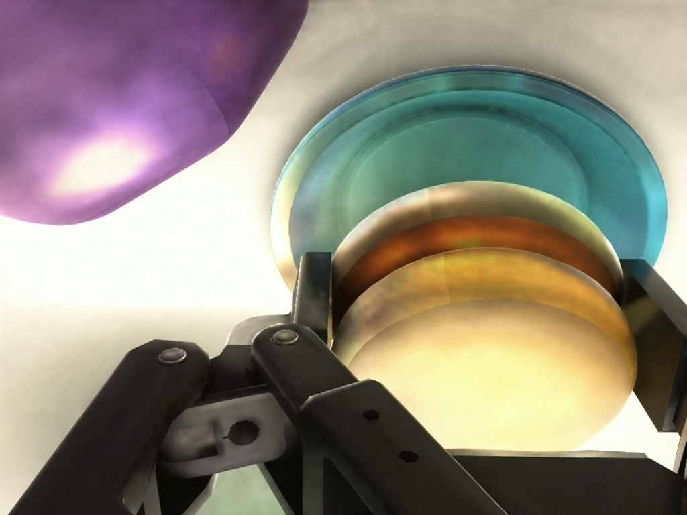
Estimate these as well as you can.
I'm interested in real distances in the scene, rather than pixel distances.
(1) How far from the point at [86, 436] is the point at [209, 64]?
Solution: roughly 6 cm
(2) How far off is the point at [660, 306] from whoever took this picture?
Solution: roughly 14 cm
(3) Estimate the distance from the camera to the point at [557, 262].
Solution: roughly 14 cm
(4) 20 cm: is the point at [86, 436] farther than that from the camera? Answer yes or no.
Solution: no
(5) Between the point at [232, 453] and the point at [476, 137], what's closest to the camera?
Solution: the point at [232, 453]
